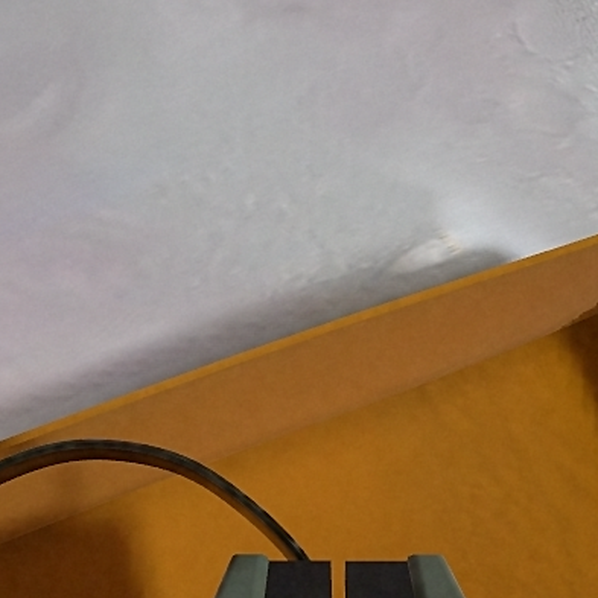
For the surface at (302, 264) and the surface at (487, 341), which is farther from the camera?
surface at (302, 264)
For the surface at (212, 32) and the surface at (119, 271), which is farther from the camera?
surface at (212, 32)
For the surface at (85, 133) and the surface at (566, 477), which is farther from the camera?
surface at (85, 133)
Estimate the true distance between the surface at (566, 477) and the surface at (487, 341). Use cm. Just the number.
3.7
